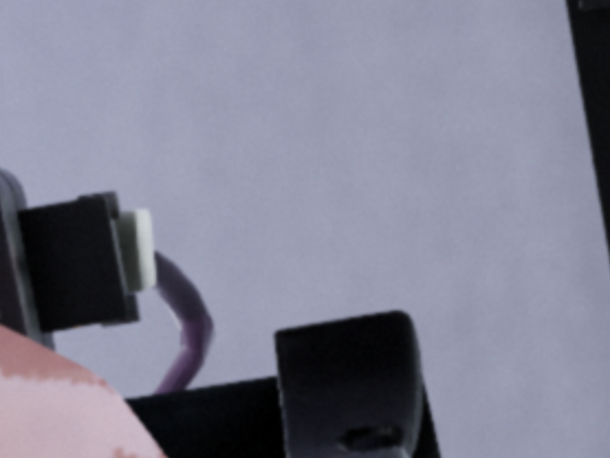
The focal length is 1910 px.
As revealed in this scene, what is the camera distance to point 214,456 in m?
0.30

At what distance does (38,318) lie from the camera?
1.120 feet

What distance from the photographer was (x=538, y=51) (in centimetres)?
67.1

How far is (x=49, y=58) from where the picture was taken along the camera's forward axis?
0.67m

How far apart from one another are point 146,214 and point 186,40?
0.31m

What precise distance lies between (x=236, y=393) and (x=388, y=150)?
36.9 cm

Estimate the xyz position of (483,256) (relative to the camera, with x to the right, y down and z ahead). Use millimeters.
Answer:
(63, 10, 669)

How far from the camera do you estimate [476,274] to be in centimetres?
66.9

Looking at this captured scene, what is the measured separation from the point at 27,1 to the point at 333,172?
4.79 inches

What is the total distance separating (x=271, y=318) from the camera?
668 millimetres

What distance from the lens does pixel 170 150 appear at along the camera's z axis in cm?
67.0

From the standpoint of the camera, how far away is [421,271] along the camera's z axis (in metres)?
0.67

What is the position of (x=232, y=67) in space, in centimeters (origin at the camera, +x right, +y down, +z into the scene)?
(-2.5, -5.6, 67.0)

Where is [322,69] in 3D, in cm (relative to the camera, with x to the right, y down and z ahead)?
(0.6, -5.6, 67.0)

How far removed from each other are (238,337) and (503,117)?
12.0 cm

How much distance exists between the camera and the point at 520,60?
67.0cm
